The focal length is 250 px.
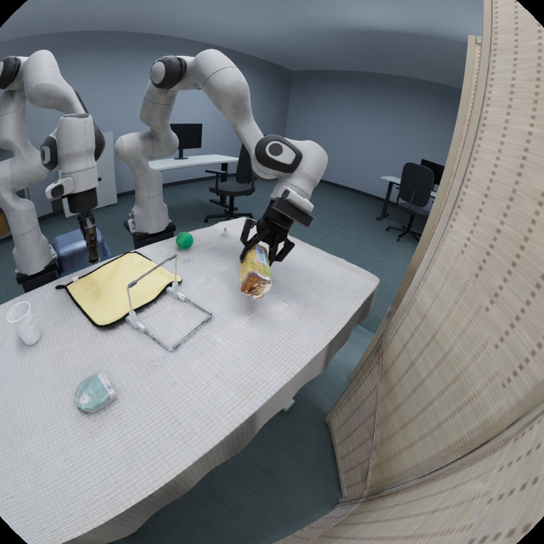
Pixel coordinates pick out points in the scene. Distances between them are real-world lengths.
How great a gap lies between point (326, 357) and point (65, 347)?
0.620 meters

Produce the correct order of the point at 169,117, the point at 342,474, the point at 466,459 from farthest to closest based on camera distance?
the point at 342,474 > the point at 169,117 > the point at 466,459

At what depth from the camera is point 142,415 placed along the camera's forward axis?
0.341 metres

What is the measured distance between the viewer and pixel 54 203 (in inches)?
14.59

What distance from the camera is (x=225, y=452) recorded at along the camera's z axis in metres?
0.360

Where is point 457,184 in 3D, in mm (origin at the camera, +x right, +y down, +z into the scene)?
(430, -204, 448)

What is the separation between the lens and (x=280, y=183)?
0.569 meters

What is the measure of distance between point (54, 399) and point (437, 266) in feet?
2.900

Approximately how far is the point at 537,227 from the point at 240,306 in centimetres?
66.1

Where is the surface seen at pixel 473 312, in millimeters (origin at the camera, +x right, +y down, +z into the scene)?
(406, 82, 391)

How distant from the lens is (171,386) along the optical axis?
405 millimetres

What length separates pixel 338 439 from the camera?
2.920 ft

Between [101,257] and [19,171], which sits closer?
[19,171]

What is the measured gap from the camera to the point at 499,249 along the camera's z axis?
334 mm

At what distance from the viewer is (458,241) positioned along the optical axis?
1.495 ft

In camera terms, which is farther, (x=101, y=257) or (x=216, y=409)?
(x=101, y=257)

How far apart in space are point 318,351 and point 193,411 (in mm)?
286
